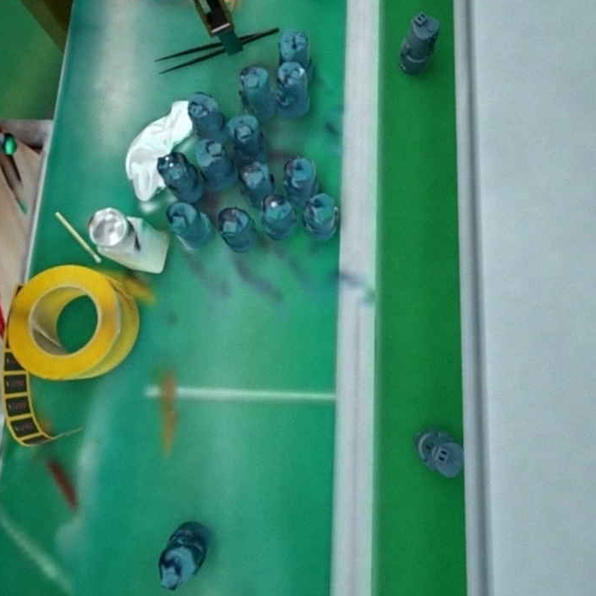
The distance from the yellow tape roll at (26, 326) to the blue cylinder at (207, 112) is 32.5 centimetres.
The distance from point (318, 238) to point (139, 243) is 21.2 centimetres.
The Euclidean distance from point (263, 77) to point (300, 160) measures 12.0 centimetres.
The camera is separated from the yellow tape roll at (26, 326) by 53.0 centimetres.
